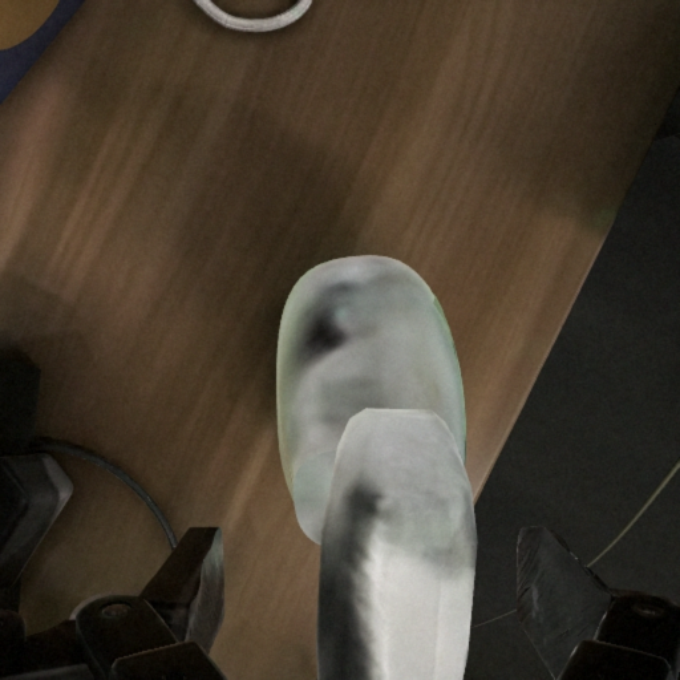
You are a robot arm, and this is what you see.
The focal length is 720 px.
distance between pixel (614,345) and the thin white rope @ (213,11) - 798 millimetres.
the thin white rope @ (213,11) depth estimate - 362 millimetres.
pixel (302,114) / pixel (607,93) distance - 161 millimetres.
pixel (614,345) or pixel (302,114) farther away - Pixel (614,345).
